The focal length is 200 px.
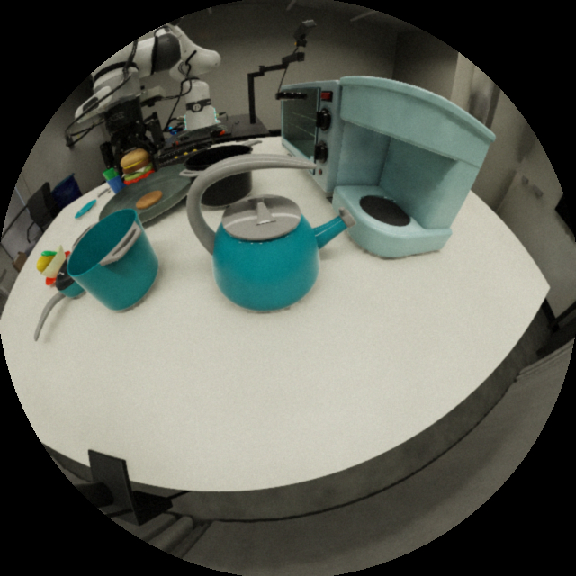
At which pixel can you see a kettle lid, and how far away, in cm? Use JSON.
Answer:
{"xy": [256, 210], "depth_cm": 16.5}

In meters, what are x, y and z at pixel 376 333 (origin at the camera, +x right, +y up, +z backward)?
(0.090, -0.046, -0.187)

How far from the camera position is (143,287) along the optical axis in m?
0.195

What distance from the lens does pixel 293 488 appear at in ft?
1.762

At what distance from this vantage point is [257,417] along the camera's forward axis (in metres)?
0.142

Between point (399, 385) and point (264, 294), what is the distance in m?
0.154

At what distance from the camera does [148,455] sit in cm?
10.6

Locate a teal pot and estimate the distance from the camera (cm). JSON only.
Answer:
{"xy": [122, 251], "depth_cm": 13.8}

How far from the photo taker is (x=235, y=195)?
0.294 m

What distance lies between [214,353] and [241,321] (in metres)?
0.041

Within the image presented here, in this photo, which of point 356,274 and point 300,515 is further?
point 300,515

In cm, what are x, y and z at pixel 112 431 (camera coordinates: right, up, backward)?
(-18.2, -14.9, -11.1)

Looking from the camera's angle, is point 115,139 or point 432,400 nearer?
point 432,400

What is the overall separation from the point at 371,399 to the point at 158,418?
0.196m

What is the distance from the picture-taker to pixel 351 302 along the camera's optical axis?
0.682ft

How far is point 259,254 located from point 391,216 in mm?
196

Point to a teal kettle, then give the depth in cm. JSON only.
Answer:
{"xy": [233, 259], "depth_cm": 16.1}

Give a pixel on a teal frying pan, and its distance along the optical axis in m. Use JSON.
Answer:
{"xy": [76, 292], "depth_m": 0.191}

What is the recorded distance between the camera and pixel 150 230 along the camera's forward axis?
28.6cm

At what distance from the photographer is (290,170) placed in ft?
1.345

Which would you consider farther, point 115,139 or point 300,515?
point 300,515
